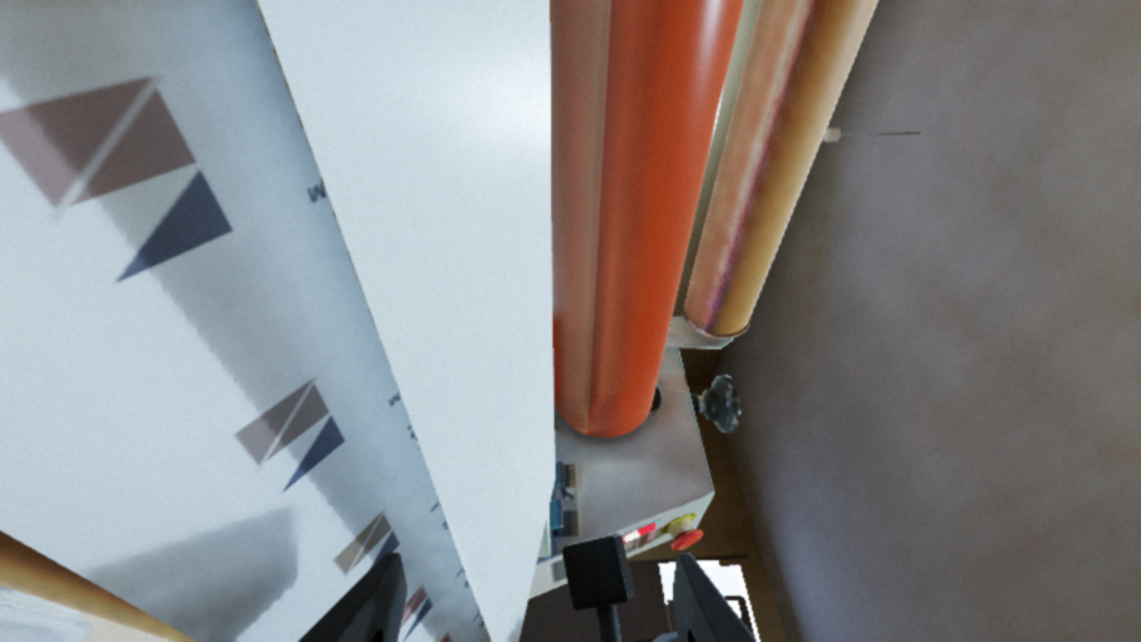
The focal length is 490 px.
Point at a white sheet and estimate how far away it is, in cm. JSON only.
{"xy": [433, 238], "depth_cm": 8.8}
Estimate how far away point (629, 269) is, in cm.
38.1
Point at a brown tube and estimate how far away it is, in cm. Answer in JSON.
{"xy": [782, 91], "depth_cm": 41.5}
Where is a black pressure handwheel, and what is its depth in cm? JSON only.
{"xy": [722, 401], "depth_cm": 62.6}
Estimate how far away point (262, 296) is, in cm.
8.3
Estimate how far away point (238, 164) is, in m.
0.07
